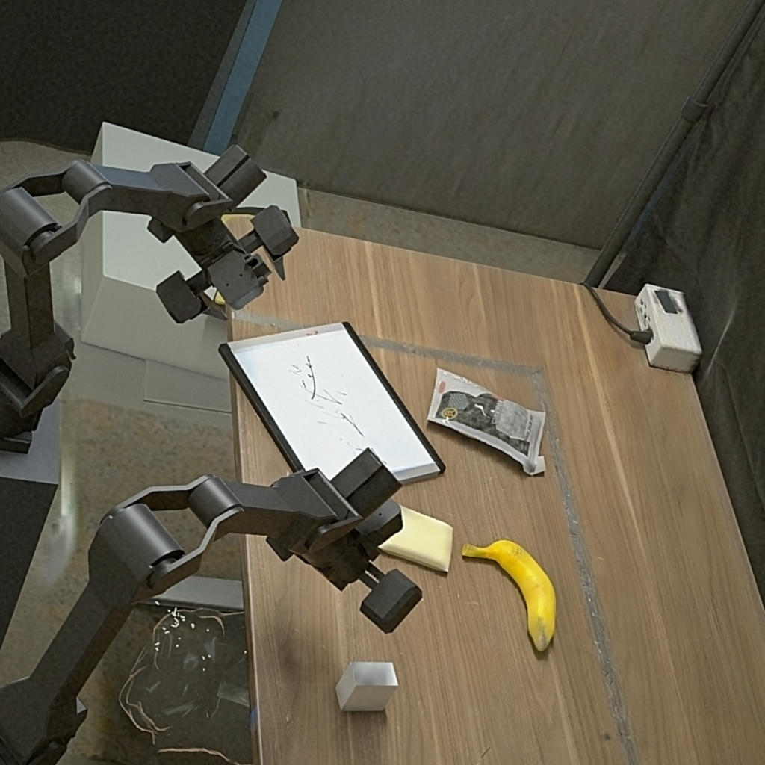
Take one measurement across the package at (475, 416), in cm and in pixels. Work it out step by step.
Physical size: about 16.2 cm
Edges: (432, 398), (540, 445)
Apparent size = sqrt((540 - 432)^2 + (445 - 398)^2) = 118 px
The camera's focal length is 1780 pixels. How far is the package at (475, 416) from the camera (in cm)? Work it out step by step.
Distance from the camera = focal length * physical size / apparent size = 1780 * 16.2 / 118 = 244.4 cm
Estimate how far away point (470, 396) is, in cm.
243.1
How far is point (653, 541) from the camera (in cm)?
242.9
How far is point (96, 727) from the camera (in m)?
2.95
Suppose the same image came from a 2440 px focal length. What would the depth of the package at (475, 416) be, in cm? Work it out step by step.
Distance from the camera = focal length * physical size / apparent size = 2440 * 16.2 / 118 = 335.0 cm
